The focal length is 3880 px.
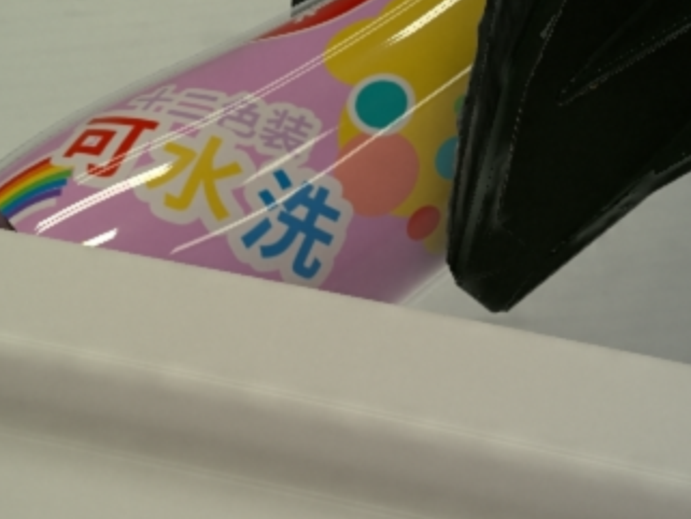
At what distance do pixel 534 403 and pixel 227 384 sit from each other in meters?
0.024

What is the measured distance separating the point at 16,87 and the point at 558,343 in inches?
16.86

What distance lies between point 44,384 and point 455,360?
0.107 feet

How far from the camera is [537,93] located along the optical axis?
499 millimetres

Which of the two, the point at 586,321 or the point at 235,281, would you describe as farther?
the point at 586,321

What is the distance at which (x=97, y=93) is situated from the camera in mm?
702

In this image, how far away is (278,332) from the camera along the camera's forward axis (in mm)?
293

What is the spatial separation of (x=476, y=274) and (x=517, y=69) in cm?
3.5

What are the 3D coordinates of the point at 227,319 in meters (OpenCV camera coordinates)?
(-0.009, 0.005, 0.295)

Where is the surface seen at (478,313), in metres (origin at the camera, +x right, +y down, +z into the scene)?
(0.022, 0.009, 0.644)

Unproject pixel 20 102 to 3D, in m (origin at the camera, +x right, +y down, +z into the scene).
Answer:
(-0.059, -0.028, 0.704)

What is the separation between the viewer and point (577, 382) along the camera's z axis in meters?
0.284

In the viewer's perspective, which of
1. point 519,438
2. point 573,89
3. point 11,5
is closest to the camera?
point 519,438

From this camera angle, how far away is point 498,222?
0.510m

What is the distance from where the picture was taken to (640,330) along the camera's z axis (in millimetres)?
634

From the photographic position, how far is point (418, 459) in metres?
0.284

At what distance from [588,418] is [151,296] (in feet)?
0.125

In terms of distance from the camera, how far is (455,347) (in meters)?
0.289

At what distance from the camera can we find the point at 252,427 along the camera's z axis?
0.289 meters

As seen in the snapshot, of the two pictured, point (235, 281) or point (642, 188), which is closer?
point (235, 281)

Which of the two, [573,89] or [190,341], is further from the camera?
[573,89]

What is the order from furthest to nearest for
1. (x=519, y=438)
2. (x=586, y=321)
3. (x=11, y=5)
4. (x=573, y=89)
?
1. (x=11, y=5)
2. (x=586, y=321)
3. (x=573, y=89)
4. (x=519, y=438)

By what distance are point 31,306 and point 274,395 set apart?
2.3 centimetres
